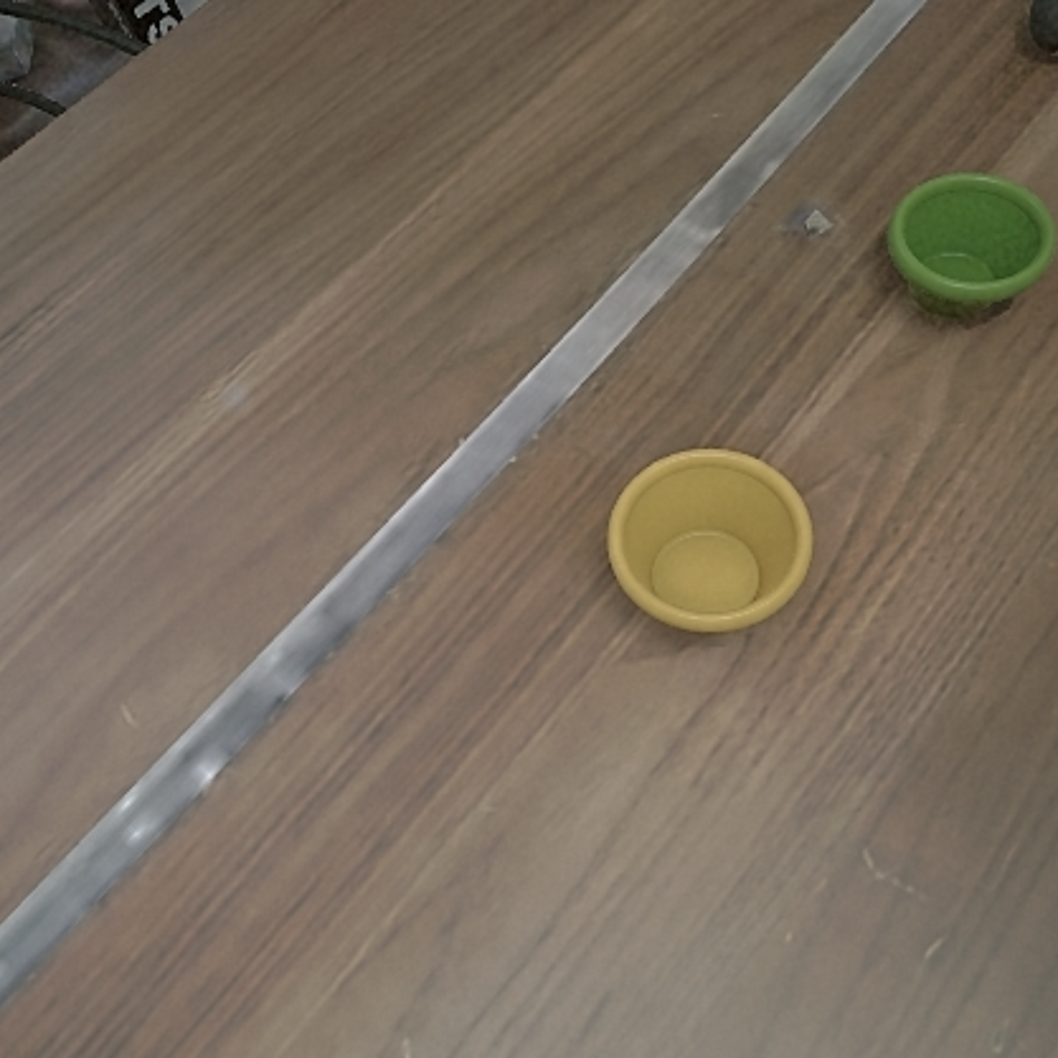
breadth of the small yellow stacking cup at (673, 516): 6 centimetres
the green stacking cup at (1005, 252) aperture needed: 5 centimetres
the green stacking cup at (1005, 252) depth value: 32 centimetres
